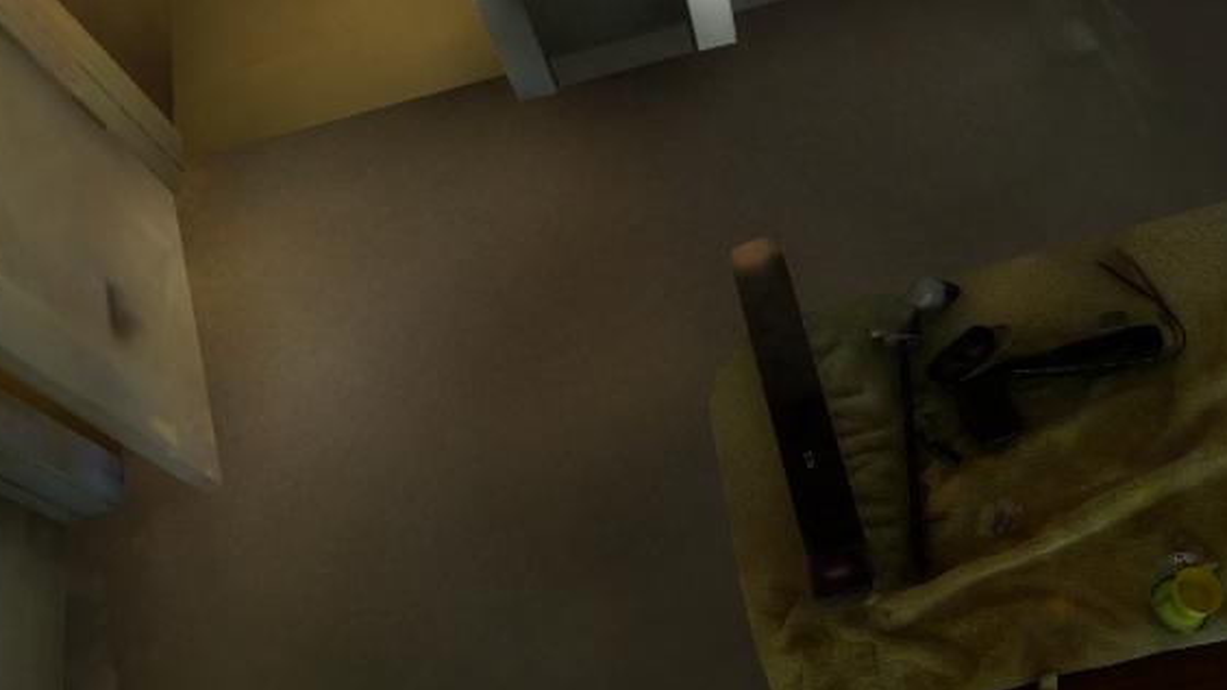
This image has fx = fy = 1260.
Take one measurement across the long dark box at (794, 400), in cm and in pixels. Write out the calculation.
Real size ≈ 54.7 cm
Endpoints: (752, 241), (848, 600)
Apparent size = √((848 − 752)² + (600 − 241)²) = 372 px
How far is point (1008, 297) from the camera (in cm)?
187.9
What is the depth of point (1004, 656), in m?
1.622
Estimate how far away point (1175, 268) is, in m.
1.864
